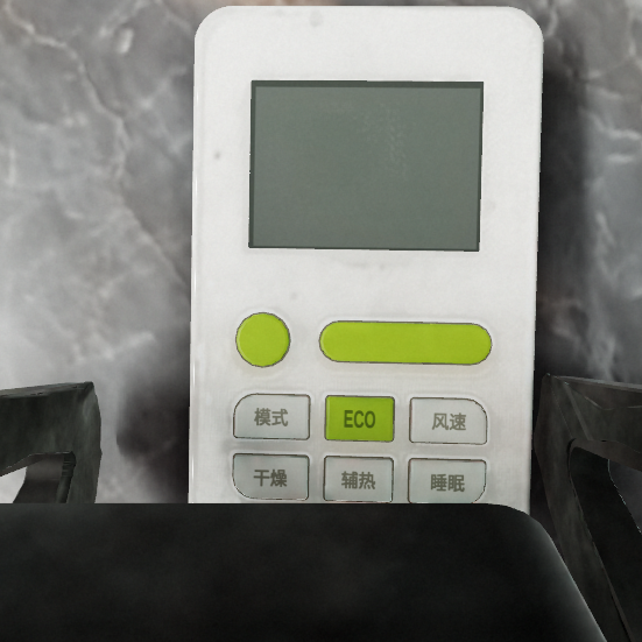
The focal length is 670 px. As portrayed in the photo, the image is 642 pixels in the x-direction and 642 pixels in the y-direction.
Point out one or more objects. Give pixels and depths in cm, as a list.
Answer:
- white remote control (410,173): 10.5 cm

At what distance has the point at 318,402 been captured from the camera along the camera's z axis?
10.6 cm

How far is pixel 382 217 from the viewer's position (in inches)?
4.14

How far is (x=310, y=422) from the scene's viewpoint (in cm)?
10.6

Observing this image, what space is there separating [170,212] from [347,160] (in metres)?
0.038

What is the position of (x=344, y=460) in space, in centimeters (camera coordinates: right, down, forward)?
(0.4, 2.2, 10.5)

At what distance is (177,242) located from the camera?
0.406ft

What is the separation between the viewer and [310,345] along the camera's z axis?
10.6cm

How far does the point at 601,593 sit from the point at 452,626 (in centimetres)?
7.6

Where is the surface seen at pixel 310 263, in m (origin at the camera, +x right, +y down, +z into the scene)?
(-0.002, -0.009, 0.105)

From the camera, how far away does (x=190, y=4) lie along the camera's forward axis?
0.404ft

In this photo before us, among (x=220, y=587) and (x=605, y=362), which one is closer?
(x=220, y=587)

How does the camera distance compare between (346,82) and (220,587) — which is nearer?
(220,587)

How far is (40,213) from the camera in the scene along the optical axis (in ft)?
0.408

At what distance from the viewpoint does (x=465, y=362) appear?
4.12 inches

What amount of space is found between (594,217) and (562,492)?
0.051 meters

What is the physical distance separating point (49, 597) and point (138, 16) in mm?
120
